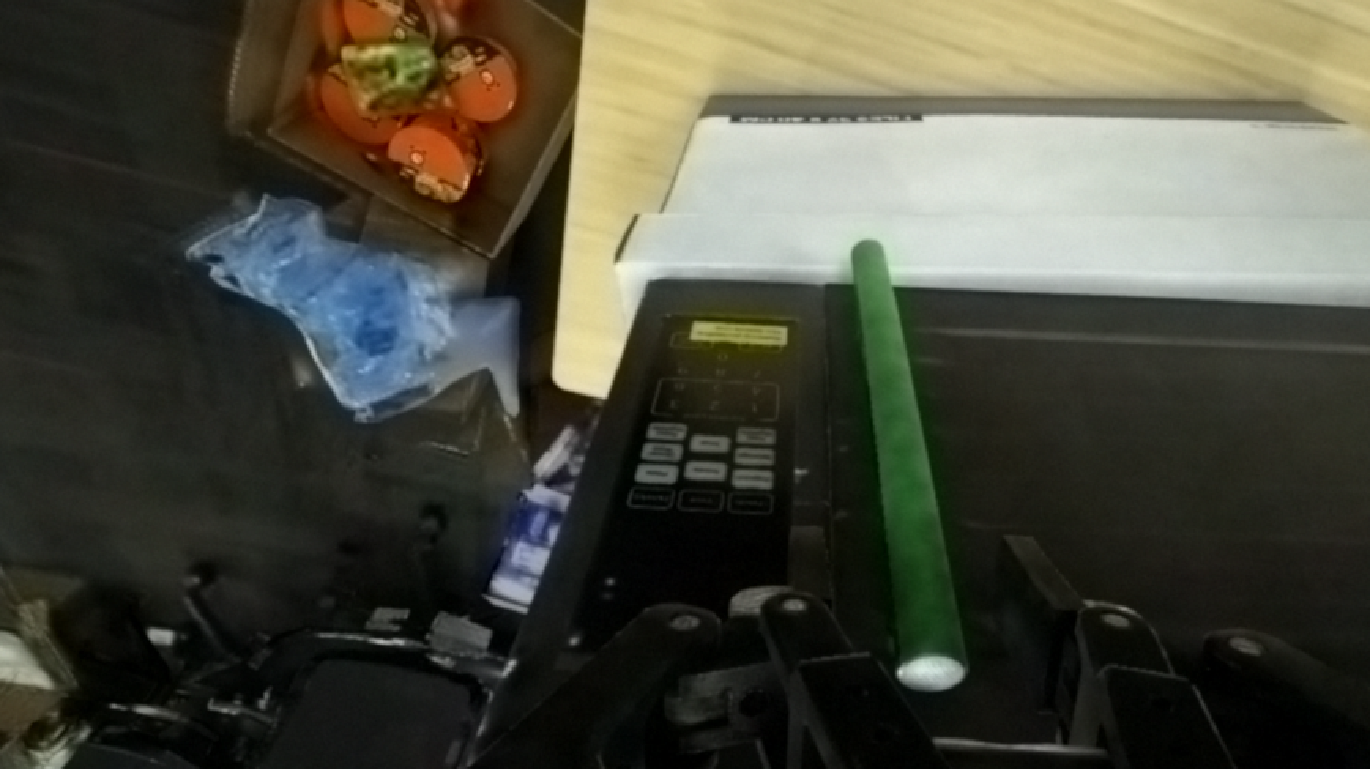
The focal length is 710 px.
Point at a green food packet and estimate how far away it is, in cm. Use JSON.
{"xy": [404, 68], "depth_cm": 122.0}
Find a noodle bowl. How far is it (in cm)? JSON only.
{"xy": [487, 76], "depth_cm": 124.5}
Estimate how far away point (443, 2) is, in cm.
124.0
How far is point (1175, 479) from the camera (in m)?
0.234
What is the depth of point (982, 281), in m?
0.344
